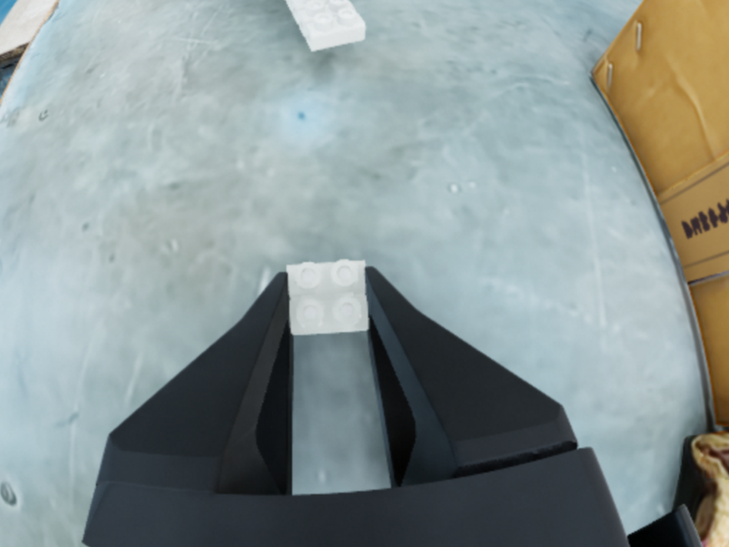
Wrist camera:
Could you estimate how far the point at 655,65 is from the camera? 13.8 cm
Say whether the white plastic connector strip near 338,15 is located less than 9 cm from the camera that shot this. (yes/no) no
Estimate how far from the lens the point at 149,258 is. 13.9 cm
